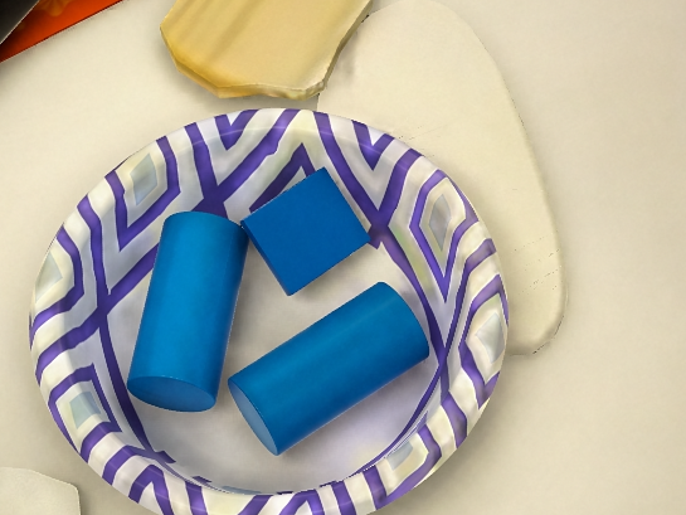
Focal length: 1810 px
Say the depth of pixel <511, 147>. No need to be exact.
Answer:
64 centimeters
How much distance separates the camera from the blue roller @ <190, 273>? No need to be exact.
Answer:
59 centimeters
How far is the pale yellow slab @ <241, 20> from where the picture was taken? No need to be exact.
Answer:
66 centimeters
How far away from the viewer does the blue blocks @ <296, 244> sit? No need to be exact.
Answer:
60 centimeters
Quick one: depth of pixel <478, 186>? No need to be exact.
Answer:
63 centimeters
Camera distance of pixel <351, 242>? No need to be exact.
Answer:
61 centimeters
